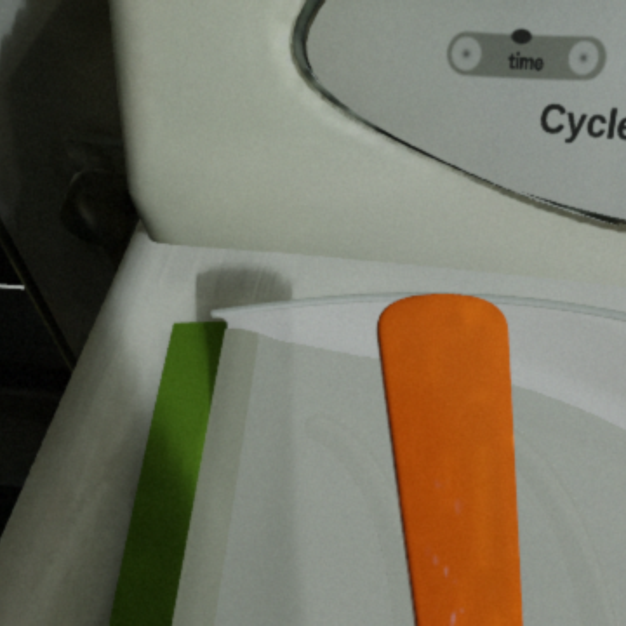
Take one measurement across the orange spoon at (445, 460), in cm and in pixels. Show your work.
Actual size ~ 2.0 cm
Edge pixels: (393, 463), (514, 457)
Size in the image = sqrt((514 - 393)**2 + (463 - 457)**2) = 121 px
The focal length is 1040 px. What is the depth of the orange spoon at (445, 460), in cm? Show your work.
Depth = focal length * actual size / size in the image = 1040 * 2.0 / 121 = 17.2 cm
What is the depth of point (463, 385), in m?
0.17
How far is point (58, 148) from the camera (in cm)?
78.0
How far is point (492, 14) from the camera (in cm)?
25.0
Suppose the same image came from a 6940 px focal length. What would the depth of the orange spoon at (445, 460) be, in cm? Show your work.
Depth = focal length * actual size / size in the image = 6940 * 2.0 / 121 = 114.7 cm
